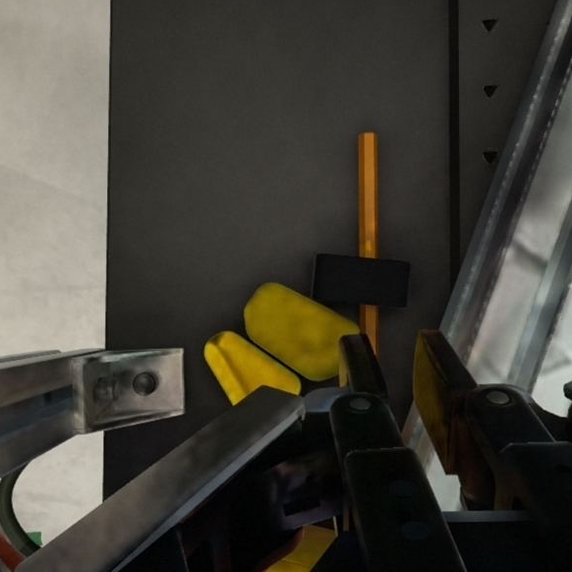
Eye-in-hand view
**The pencil @ (x=368, y=167) to the black block @ (x=360, y=288), how far? Measure in centimeters. A rough figure will do.**
5

**How far is the surface at (x=249, y=456) from where the picture was taken? Measure in centimeters. A rough figure will do.**
10

**What's the depth to the pencil @ (x=368, y=167)? Measure in centimeters. A rough figure will do.**
24

**Relative to the camera, is the surface at (x=24, y=521) nearer than the black block @ (x=360, y=288)?**
No

**How much distance separates the camera from the surface at (x=75, y=1)? Measure in centimeters. A rough figure will do.**
98

**How far from the camera would you say the surface at (x=59, y=538) is? Measure in centimeters. A rough figure will do.**
8

**Along the viewing direction, how far away is the surface at (x=429, y=128)? Measure in centimeters. A rough figure will do.**
24

**Find the distance between the surface at (x=421, y=247) and the camera. Measure in centimeters. A rough figure will do.**
24

